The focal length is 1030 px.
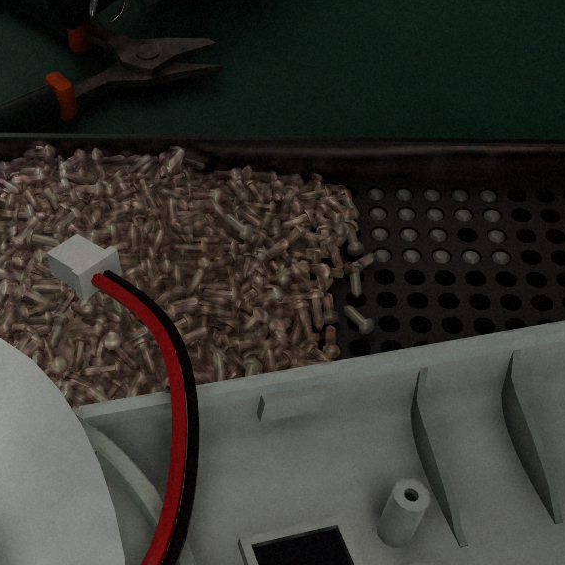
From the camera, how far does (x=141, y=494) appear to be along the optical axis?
0.328 feet

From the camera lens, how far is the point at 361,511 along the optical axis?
4.62 inches

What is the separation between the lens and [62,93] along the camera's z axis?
25.4 centimetres

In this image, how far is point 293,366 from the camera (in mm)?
186

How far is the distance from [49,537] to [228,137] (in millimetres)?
144

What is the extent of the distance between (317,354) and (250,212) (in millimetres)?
38

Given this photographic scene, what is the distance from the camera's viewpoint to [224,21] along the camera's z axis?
293 mm

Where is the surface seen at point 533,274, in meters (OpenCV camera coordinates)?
(0.050, -0.002, 0.210)

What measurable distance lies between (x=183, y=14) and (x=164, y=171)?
9.9 cm

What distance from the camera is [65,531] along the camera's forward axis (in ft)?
0.277

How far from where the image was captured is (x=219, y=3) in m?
0.299

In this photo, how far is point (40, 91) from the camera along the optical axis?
253 millimetres

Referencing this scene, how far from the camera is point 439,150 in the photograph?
220 millimetres

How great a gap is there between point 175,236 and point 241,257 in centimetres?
1.4

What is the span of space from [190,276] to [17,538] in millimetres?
120

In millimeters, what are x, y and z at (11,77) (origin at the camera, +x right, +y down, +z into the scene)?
(-74, -56, 274)

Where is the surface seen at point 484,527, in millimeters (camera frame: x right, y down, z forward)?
(22, 27, 119)
